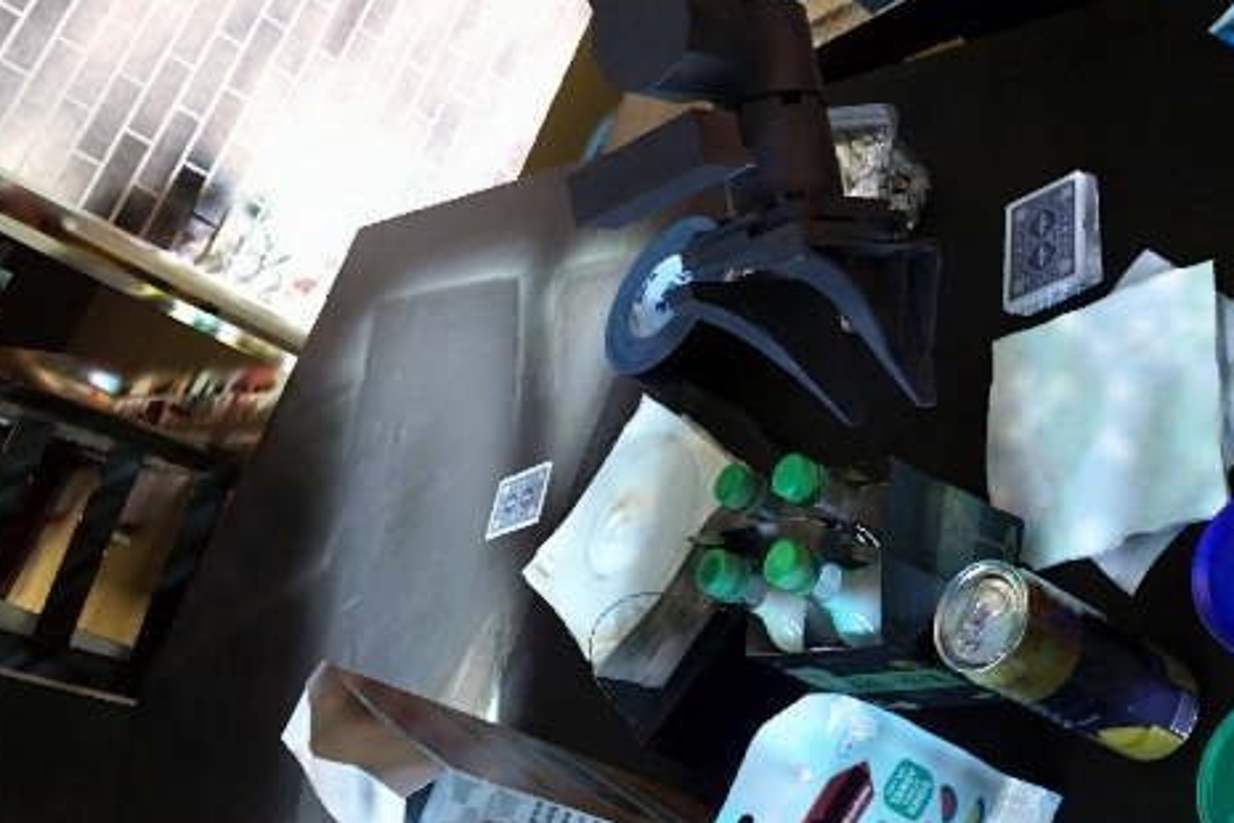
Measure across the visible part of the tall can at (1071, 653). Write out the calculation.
True span ≈ 5.4 cm
Opposite edges: (1041, 714), (1093, 610)
Span in the image = √((1093 − 1041)² + (714 − 610)²) = 116 px
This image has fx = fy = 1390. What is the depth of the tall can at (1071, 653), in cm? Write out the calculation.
Depth = focal length × true span / span in the image = 1390 × 5.4 / 116 = 64.7 cm
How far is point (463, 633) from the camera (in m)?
1.292
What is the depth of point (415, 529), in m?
1.468
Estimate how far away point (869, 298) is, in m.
0.662
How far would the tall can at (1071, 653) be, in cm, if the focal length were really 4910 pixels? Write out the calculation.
Depth = focal length × true span / span in the image = 4910 × 5.4 / 116 = 228.6 cm
